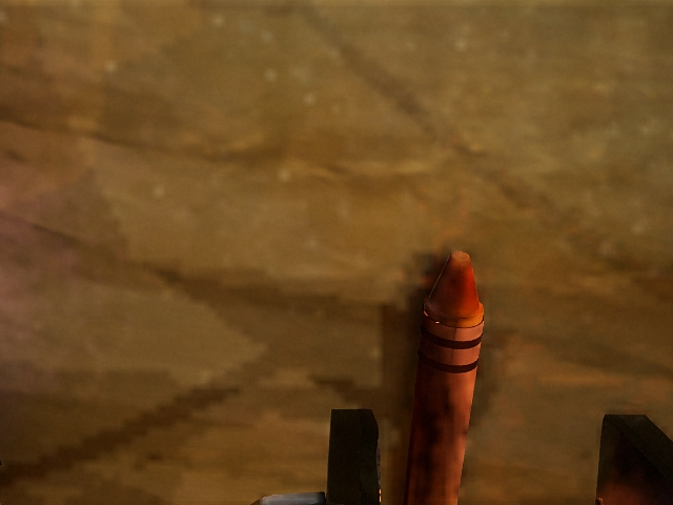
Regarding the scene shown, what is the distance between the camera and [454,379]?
7.09 inches

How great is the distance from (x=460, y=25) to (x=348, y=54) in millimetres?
17

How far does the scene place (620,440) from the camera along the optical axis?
0.503ft

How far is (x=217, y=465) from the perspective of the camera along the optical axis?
20.1 centimetres

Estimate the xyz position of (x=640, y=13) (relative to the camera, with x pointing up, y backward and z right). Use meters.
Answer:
(0.036, -0.146, 0.046)

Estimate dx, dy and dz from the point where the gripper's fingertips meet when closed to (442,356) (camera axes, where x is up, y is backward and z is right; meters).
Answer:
(0.017, -0.010, -0.006)

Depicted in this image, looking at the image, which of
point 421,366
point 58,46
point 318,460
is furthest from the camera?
point 318,460

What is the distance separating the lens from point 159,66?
0.487 ft

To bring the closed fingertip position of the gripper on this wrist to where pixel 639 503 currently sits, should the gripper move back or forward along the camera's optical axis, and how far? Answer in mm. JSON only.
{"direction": "back", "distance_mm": 20}

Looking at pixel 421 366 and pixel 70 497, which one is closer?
pixel 421 366

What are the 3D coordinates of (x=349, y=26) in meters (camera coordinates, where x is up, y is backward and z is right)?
(0.034, -0.146, 0.002)

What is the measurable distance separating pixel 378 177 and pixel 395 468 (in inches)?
2.83

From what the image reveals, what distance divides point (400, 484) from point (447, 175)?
3.03 inches

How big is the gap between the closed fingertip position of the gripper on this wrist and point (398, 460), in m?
0.04

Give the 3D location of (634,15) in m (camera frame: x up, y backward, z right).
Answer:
(0.036, -0.147, 0.045)

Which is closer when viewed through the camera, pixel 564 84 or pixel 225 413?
pixel 564 84

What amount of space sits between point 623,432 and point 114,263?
3.57 inches

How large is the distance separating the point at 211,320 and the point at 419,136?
53 mm

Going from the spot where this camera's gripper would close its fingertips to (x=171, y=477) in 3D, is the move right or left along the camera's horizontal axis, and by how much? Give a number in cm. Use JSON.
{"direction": "left", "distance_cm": 6.0}

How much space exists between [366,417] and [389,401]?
1.39 inches

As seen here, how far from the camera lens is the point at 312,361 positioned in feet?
0.61

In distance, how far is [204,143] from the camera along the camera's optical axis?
0.16m

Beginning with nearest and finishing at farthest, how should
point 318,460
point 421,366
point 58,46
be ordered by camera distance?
point 58,46
point 421,366
point 318,460

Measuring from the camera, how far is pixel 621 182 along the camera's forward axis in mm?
164

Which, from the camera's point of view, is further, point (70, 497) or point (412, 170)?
point (70, 497)

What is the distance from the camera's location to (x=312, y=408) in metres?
0.19

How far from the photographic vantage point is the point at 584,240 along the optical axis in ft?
0.56
